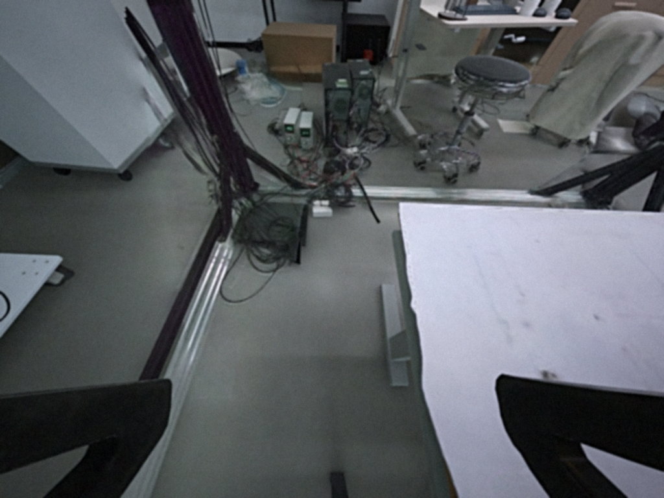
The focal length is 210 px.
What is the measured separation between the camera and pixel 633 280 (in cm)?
38.4

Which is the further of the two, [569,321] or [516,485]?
[569,321]

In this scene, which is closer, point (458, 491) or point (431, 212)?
point (458, 491)

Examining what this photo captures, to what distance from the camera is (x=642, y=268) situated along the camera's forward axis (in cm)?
39.8

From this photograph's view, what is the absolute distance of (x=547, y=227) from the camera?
1.459 feet

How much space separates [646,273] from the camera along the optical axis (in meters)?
0.392

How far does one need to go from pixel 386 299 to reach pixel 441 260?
55.5cm

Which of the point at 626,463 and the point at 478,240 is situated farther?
the point at 478,240

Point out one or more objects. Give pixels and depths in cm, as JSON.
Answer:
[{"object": "computer", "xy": [335, 131], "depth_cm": 143.8}, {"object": "power supply", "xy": [308, 136], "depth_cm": 144.8}, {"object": "stool", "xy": [476, 82], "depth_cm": 96.5}]

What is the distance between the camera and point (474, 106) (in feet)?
3.785

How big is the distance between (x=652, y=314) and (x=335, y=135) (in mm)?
1528

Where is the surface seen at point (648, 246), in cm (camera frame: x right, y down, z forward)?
(65.0, -0.5, 42.5)

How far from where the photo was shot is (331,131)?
4.712 feet

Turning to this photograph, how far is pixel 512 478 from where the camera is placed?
0.244m

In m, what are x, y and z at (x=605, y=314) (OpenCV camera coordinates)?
(0.462, 0.110, 0.350)

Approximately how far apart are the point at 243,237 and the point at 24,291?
83.0 centimetres

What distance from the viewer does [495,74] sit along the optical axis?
95.7 centimetres

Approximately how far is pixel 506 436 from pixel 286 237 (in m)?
1.005
